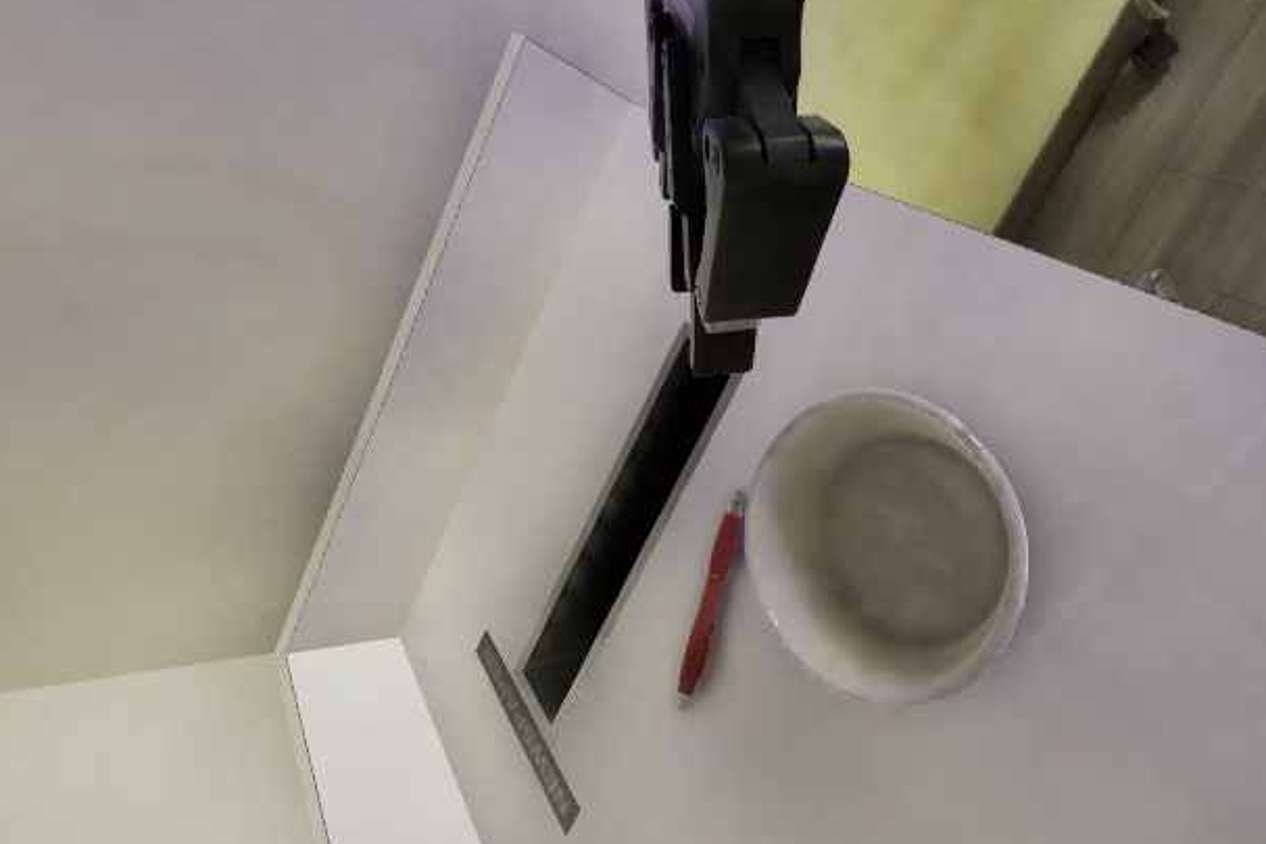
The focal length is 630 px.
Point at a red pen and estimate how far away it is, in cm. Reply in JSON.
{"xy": [695, 674], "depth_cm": 38.1}
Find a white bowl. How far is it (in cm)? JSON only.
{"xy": [914, 615], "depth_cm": 29.8}
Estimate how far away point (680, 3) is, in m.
0.166
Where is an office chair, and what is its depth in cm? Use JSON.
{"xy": [1164, 44], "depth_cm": 100.7}
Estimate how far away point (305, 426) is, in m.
0.516
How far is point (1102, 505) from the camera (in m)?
0.267
